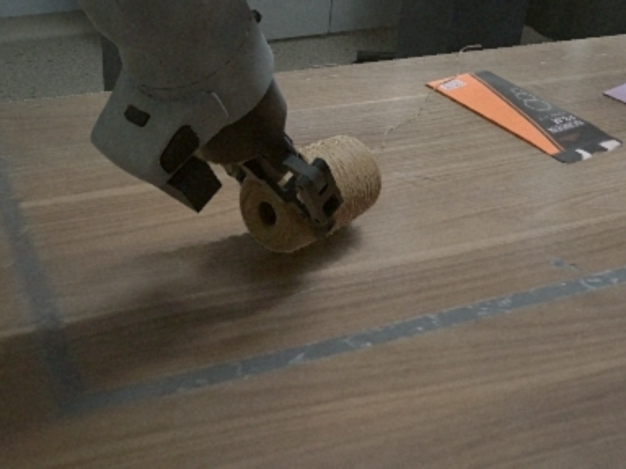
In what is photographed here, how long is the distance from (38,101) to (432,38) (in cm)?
70.8

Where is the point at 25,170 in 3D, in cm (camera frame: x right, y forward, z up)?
(-26.5, 86.0, 5.9)

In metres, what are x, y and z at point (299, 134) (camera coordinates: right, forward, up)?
(-0.014, 0.961, 0.102)

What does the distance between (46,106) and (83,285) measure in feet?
1.055

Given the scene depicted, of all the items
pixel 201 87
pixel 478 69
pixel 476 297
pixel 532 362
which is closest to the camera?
pixel 201 87

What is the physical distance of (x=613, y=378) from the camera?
26.66 inches

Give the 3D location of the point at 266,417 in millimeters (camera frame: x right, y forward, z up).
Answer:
(-30, 616, -120)

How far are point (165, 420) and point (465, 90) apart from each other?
23.80 inches

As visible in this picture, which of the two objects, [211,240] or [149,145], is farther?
[211,240]

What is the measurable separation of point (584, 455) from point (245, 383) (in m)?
0.226

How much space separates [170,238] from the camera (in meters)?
0.784

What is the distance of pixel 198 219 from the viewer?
81.2cm

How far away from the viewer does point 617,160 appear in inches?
37.93

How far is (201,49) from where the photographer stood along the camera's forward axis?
22.01 inches

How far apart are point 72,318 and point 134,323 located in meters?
0.046

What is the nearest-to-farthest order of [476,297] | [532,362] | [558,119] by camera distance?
[532,362], [476,297], [558,119]

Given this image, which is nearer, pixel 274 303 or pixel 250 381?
pixel 250 381

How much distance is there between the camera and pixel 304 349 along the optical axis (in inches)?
26.67

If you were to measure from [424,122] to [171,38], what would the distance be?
504 mm

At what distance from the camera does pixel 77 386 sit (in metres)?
0.626

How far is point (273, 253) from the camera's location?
0.777 meters

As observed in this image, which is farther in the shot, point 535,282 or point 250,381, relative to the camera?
point 535,282

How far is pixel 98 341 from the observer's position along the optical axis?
667mm
